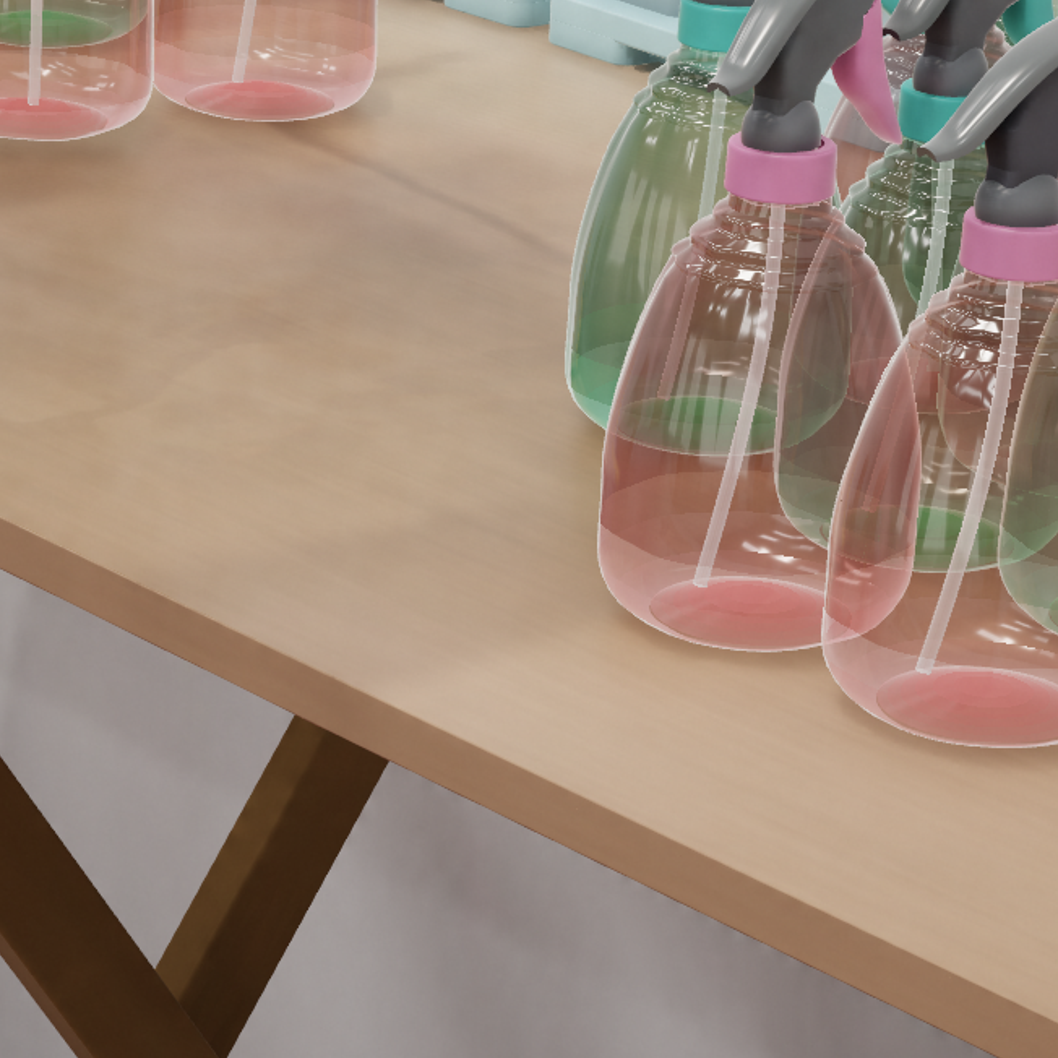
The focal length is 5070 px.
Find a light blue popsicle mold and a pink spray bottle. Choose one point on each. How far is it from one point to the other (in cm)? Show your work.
Light blue popsicle mold: pixel (609, 38), depth ≈ 200.3 cm
Pink spray bottle: pixel (273, 38), depth ≈ 186.7 cm
Gap in the image plane ≈ 12.4 cm
Depth gap = 200.3 − 186.7 = 13.6 cm
Total distance = √(gap in the image plane² + depth gap²) = √(12.4² + 13.6²) = 18.4 cm
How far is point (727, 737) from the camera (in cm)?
131.7
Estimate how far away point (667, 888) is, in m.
1.25
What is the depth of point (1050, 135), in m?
1.30
